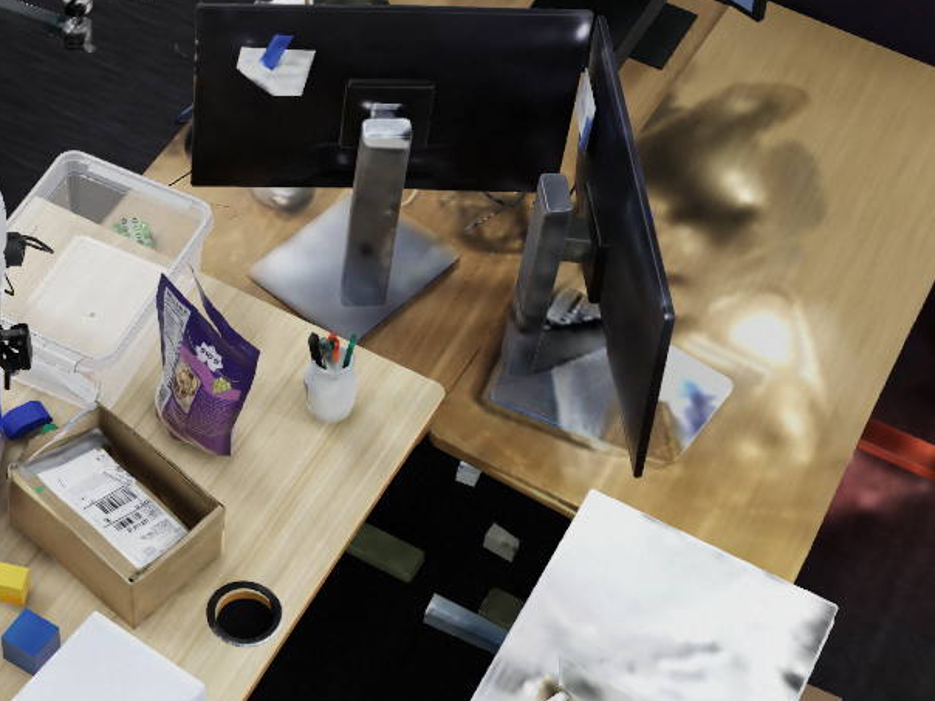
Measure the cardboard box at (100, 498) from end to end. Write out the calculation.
Actual size ≈ 26.6 cm
Endpoints: (32, 437), (191, 579)
Size in pixels = √((191 − 32)² + (579 − 437)²) = 213 px
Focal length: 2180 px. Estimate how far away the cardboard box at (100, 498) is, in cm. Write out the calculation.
Distance from the camera = focal length × actual size ÷ size in pixels = 2180 × 26.6 ÷ 213 = 272.2 cm
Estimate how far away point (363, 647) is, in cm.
367.2
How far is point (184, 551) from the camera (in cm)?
265.7
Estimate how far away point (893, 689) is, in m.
3.651
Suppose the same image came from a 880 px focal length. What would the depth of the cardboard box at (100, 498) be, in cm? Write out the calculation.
Distance from the camera = focal length × actual size ÷ size in pixels = 880 × 26.6 ÷ 213 = 109.9 cm
